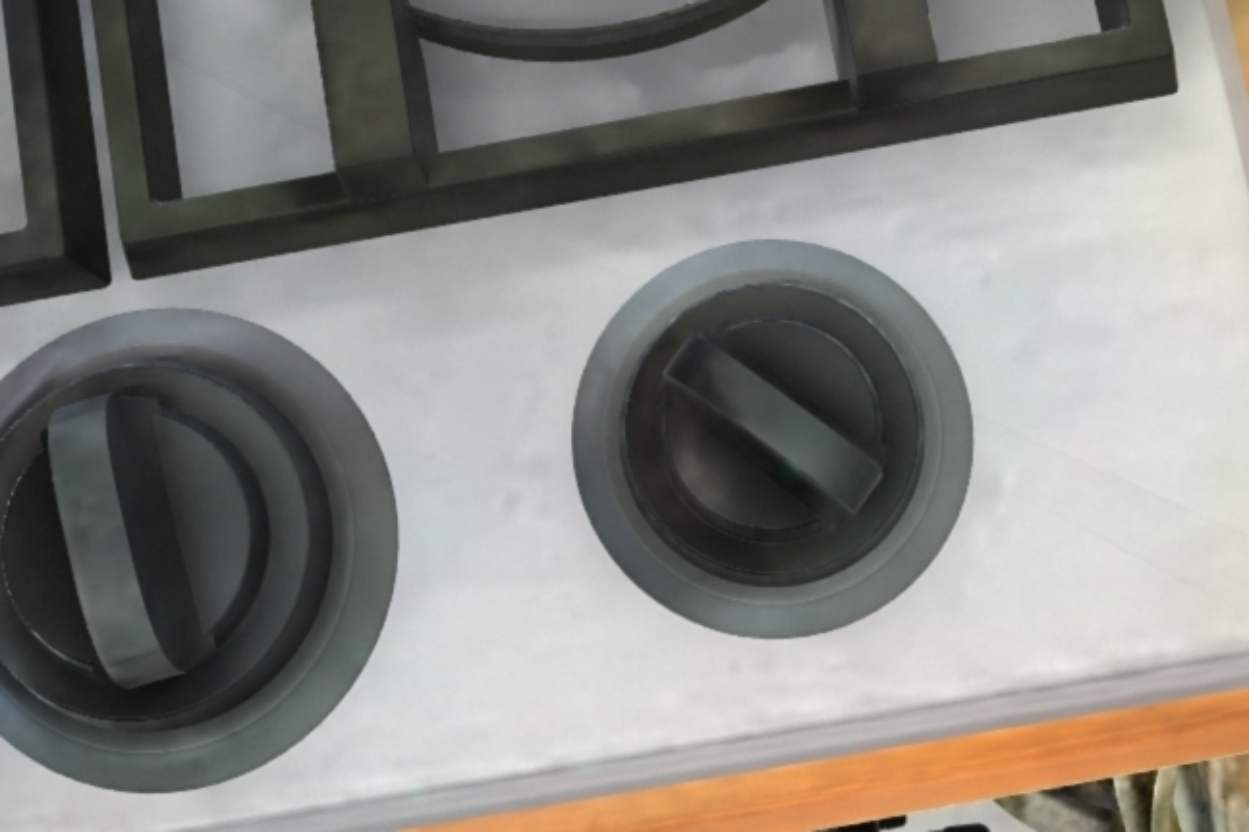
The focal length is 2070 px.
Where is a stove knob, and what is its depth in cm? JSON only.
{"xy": [748, 416], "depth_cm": 24.2}
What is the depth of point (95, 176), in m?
0.274
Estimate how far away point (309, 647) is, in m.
0.259
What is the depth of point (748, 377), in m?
0.243
